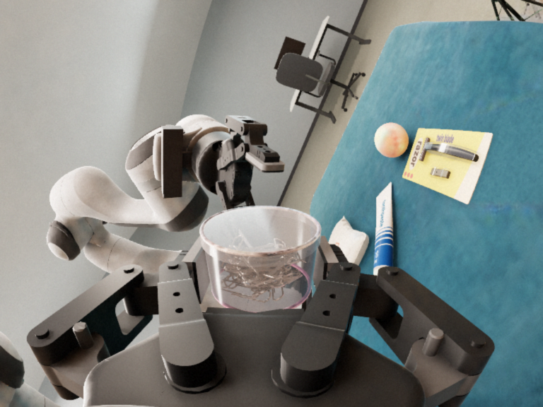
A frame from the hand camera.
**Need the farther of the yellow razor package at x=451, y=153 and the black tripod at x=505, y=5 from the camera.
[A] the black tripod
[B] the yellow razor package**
[A]

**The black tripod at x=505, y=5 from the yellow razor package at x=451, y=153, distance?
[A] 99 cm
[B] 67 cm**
[A]

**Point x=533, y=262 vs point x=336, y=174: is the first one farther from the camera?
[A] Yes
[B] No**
[B]

